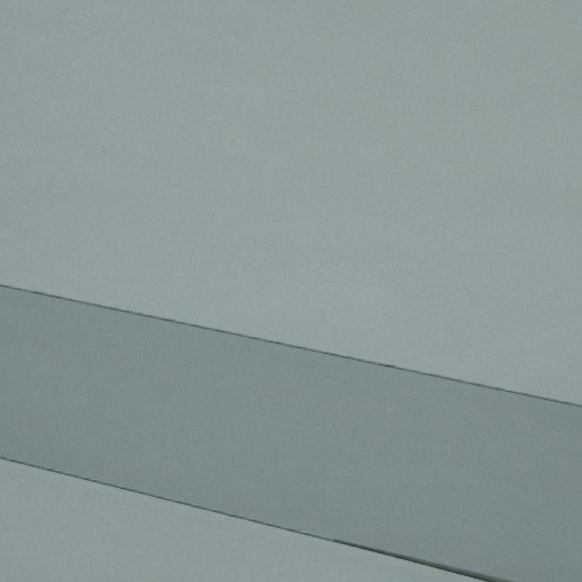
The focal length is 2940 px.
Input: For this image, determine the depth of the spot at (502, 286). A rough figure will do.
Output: 52 cm
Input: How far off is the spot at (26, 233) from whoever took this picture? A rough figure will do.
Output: 51 cm
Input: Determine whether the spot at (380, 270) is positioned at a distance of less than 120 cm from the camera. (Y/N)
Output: Y
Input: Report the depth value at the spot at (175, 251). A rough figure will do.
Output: 51 cm
